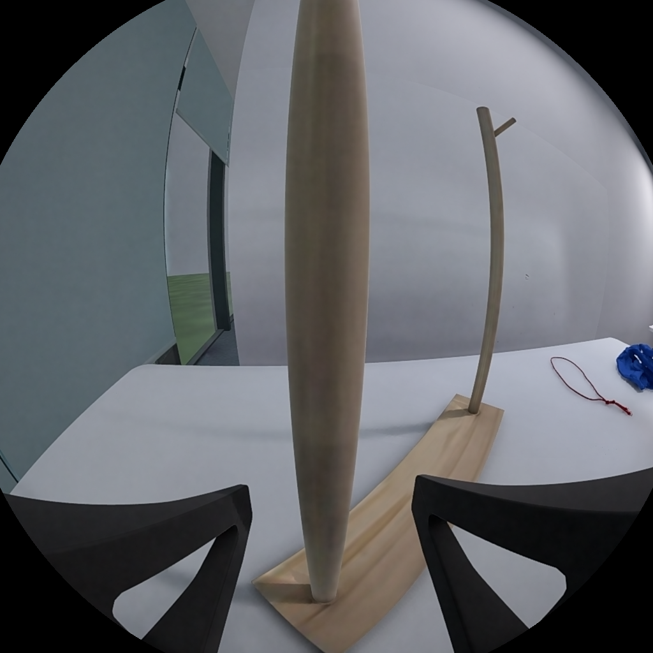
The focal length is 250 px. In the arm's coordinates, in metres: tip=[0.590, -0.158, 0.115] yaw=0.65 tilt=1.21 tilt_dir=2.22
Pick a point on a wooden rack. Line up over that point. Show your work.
Wooden rack: at (366, 571)
Going straight down, the gripper lands at: (329, 584)
Gap right in the picture: about 0.025 m
Gap up in the picture: about 0.010 m
Picture right, in the arm's axes = (cos(yaw), sin(yaw)) = (cos(0.65), sin(0.65)) = (0.796, 0.605)
Picture up, in the arm's axes = (-sin(yaw), cos(yaw)) = (-0.605, 0.796)
Move = gap right * picture right + gap up * picture up = 0.025 * (0.796, 0.605) + 0.010 * (-0.605, 0.796) = (0.014, 0.023) m
New position = tip + move = (0.590, -0.158) + (0.014, 0.023) = (0.604, -0.135) m
Distance to move = sqrt(0.014^2 + 0.023^2) = 0.027 m
Lined up before moving (within 0.02 m)? 0.027 >= 0.02, so no
